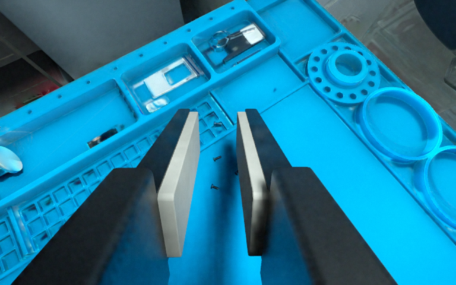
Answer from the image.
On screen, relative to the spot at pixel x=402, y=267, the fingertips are higher.
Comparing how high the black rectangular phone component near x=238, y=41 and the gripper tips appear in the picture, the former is higher.
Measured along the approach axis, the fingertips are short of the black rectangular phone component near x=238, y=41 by 0.06 m.
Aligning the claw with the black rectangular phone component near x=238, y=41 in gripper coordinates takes 0.01 m to the right and 0.03 m up.
